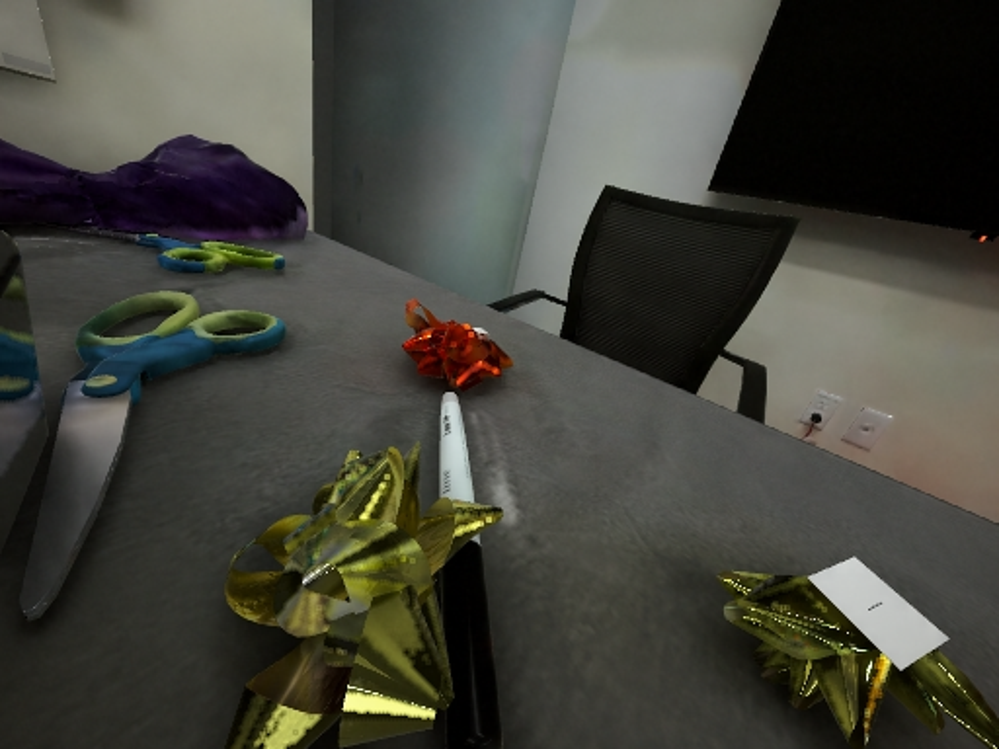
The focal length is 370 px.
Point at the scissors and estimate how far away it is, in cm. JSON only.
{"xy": [61, 525], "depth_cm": 9.3}
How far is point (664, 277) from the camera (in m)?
0.91
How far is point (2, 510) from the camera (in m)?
0.09
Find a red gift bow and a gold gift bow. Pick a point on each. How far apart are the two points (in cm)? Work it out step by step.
Red gift bow: at (457, 352), depth ≈ 19.4 cm
Gold gift bow: at (845, 652), depth ≈ 8.7 cm
Difference across the image ≈ 12.9 cm
Depth difference = 19.4 − 8.7 = 10.7 cm
Total distance = √(difference across the image² + depth difference²) = √(12.9² + 10.7²) = 16.8 cm
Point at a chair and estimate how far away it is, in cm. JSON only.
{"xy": [689, 283], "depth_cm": 88.3}
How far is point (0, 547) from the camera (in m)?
0.09
